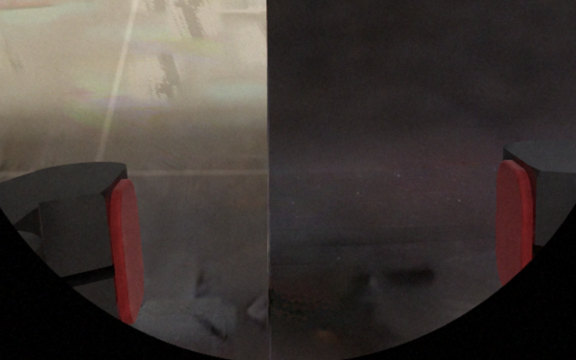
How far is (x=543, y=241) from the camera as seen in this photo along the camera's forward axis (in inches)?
5.92

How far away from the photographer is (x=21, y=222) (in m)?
0.12

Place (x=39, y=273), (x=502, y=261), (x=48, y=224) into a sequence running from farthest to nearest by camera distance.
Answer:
(x=502, y=261), (x=48, y=224), (x=39, y=273)

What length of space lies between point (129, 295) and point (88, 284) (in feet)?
0.04

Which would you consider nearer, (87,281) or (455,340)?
(455,340)

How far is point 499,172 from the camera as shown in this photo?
0.575 ft

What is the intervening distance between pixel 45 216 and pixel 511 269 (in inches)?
4.39

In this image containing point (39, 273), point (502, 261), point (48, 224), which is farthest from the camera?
point (502, 261)

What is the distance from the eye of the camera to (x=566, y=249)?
0.02m

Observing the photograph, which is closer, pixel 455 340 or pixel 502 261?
pixel 455 340

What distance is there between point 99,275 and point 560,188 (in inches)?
4.22

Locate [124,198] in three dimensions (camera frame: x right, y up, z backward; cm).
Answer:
(-4.0, -0.5, -16.0)

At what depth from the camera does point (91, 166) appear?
0.18 meters

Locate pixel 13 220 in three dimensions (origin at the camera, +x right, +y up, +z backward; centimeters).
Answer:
(-5.0, -0.7, -12.0)

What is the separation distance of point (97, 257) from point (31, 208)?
0.03 m

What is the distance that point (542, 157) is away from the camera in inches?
6.44

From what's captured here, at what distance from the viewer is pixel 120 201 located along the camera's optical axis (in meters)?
0.16

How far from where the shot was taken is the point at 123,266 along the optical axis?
0.15 metres

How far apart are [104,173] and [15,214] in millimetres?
49

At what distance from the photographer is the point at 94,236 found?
149 mm

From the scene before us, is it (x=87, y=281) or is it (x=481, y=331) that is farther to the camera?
(x=87, y=281)

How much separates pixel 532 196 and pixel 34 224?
10.8cm

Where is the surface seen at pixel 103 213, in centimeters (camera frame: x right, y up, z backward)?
(-4.2, -0.7, -15.0)
